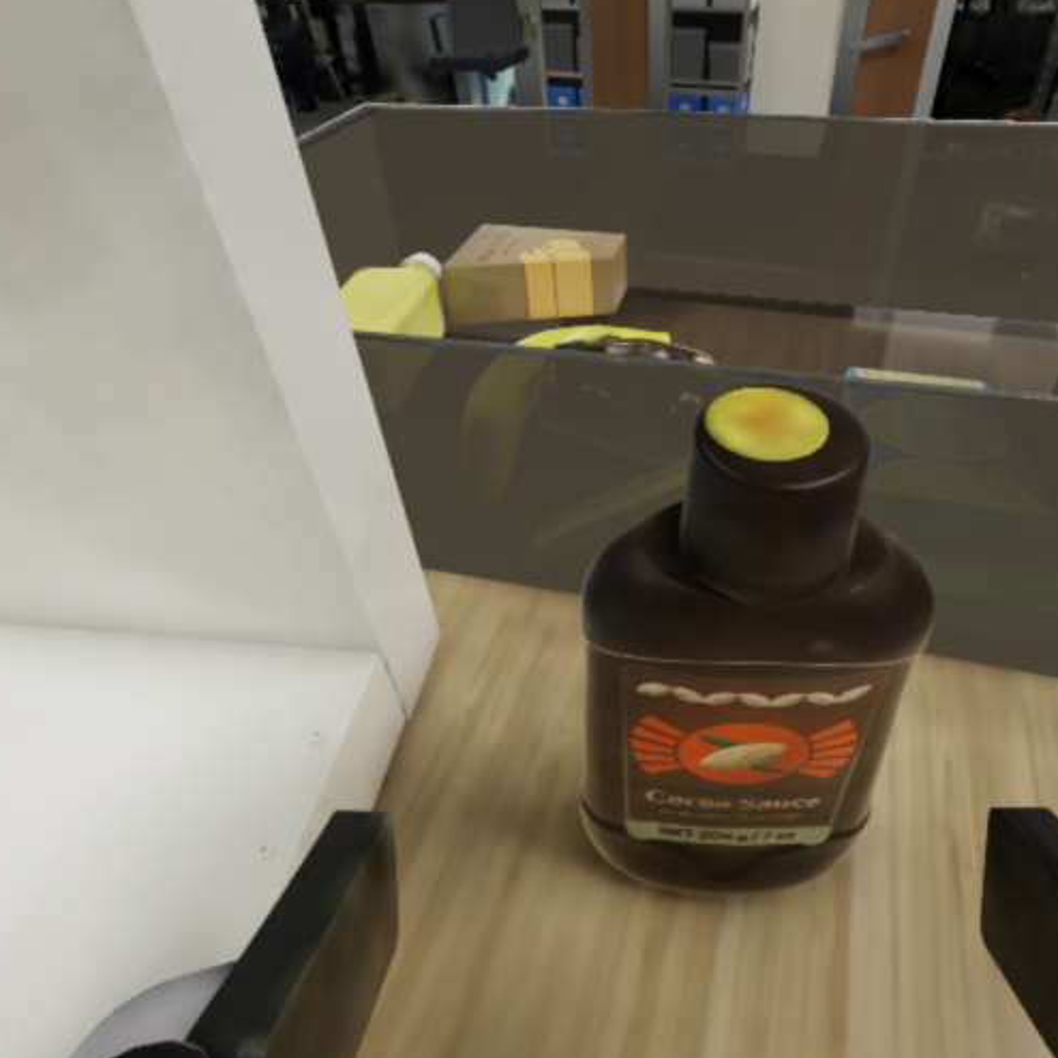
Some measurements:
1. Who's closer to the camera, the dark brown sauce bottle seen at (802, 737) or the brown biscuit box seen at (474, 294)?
the dark brown sauce bottle
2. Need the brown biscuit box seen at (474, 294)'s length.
117 mm
